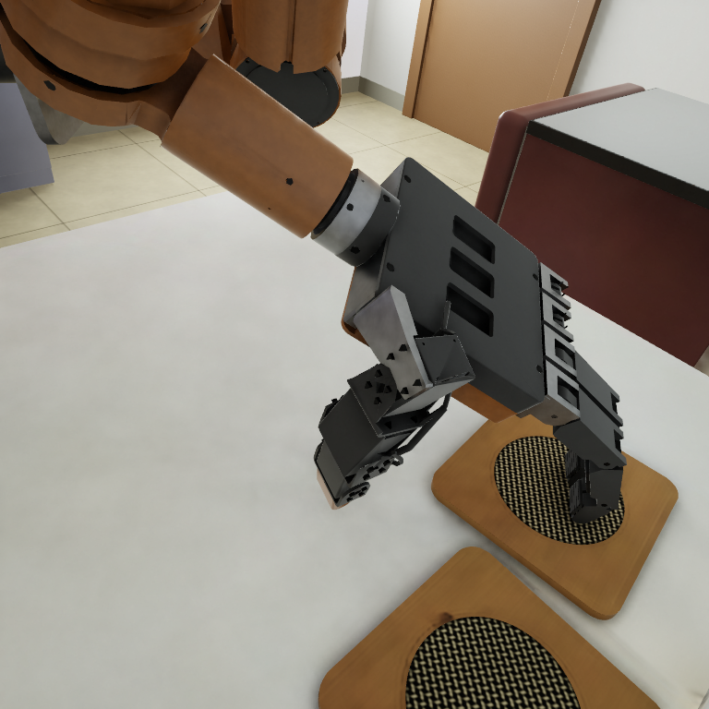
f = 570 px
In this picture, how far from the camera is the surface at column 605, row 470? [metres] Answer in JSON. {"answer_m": 0.357}
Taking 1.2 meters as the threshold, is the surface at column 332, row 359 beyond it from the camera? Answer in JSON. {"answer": false}
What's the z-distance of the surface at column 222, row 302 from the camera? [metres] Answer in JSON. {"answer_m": 0.579}
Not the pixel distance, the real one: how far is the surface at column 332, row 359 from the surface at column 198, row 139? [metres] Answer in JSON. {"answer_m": 0.293}
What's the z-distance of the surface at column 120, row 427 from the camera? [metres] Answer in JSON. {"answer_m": 0.443}
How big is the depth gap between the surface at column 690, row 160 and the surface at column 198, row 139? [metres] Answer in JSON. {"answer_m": 0.612}
